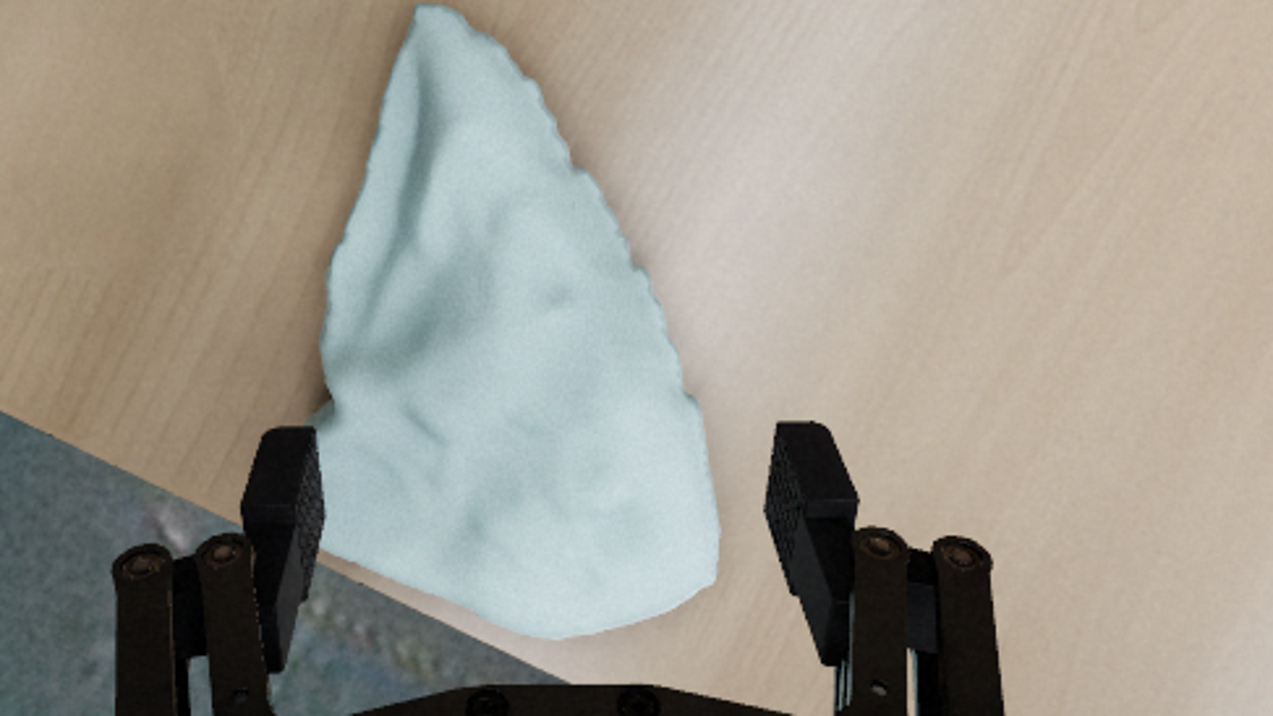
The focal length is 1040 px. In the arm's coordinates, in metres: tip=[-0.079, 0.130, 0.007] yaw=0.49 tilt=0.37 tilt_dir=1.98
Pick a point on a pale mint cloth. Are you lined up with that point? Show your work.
Pale mint cloth: pixel (518, 354)
Spot straight below the gripper: (522, 363)
Gap right in the image ~ -0.001 m
Gap up in the image ~ 0.003 m
Image right, in the arm's axes = (cos(yaw), sin(yaw)) = (cos(0.49), sin(0.49)) = (0.882, 0.471)
Image up, in the arm's axes = (-sin(yaw), cos(yaw)) = (-0.471, 0.882)
Move = gap right * image right + gap up * image up = -0.001 * (0.882, 0.471) + 0.003 * (-0.471, 0.882) = (-0.002, 0.002) m
Goal = tip + move = (-0.079, 0.130) + (-0.002, 0.002) = (-0.081, 0.132) m
Length of the move = sqrt((-0.002)**2 + 0.002**2) = 0.003 m
Lined up (within 0.02 m)? 0.003 < 0.02, so yes
